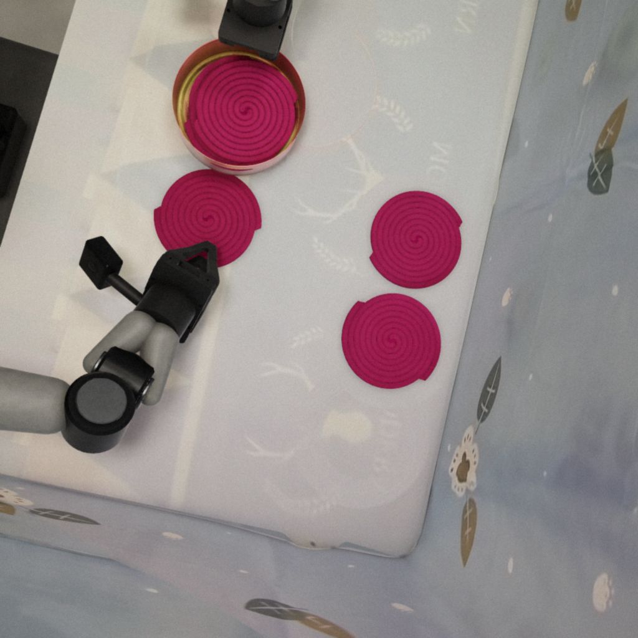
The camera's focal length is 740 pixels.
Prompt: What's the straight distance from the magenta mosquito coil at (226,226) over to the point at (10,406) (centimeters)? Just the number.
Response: 35.8

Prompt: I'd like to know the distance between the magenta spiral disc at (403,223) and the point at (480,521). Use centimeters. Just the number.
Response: 38.2

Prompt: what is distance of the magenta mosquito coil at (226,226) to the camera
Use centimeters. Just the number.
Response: 91.5

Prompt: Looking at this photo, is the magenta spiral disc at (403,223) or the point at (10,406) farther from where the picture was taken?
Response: magenta spiral disc at (403,223)

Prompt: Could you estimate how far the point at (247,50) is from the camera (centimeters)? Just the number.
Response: 91.2

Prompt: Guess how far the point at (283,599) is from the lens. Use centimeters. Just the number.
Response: 66.2

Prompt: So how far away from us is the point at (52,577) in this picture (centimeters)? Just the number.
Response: 56.1

